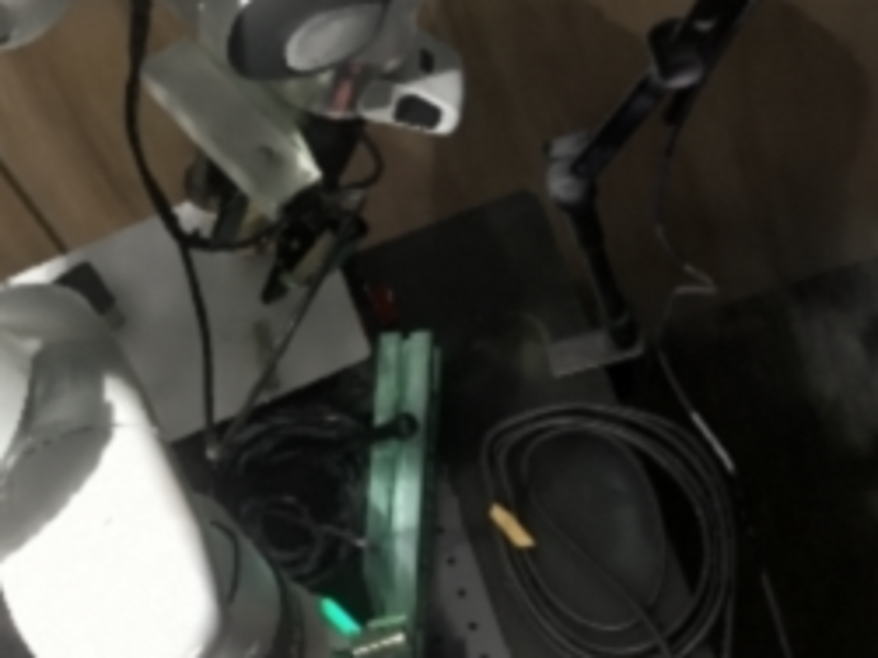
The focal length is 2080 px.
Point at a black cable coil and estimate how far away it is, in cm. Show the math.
Pixel: (725, 554)
Endpoints: (524, 617), (737, 584)
Size in pixels = sqrt((737 - 524)^2 + (617 - 584)^2) = 216 px
Physical size ≈ 14.6 cm
Depth = focal length * physical size / size in pixels = 2080 * 14.6 / 216 = 140.6 cm
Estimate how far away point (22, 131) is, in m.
1.928
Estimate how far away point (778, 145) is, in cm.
223.8
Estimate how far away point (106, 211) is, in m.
2.063
